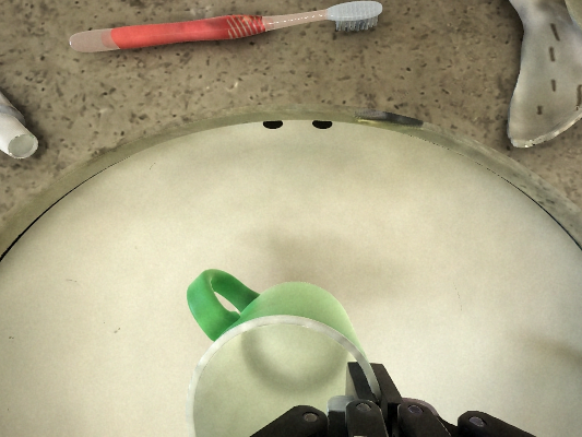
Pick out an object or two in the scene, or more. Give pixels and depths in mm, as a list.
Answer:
- toothbrush (361, 11): 197 mm

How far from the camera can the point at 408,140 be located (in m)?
0.24

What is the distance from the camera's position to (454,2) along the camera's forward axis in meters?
0.21

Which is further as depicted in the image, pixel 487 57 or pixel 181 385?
pixel 181 385

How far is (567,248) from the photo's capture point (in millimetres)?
222

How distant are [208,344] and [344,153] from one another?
212 millimetres

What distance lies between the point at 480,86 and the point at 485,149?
40 mm

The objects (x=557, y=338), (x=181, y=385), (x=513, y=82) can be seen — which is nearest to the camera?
(x=513, y=82)

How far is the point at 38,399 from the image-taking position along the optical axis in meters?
0.26

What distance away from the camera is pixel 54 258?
10.04 inches

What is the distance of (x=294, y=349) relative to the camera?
8.28 inches

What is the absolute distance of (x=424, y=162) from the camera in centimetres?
25.3

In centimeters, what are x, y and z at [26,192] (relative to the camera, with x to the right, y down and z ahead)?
(-15.4, -1.5, 20.6)

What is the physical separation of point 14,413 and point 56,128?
20.4 centimetres

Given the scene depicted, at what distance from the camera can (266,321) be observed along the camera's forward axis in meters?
0.13

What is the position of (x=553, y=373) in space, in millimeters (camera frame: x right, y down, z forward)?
(201, 118, 247)

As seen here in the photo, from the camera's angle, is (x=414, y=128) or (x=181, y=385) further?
(x=181, y=385)

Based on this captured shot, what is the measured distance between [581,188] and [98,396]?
1.260 ft
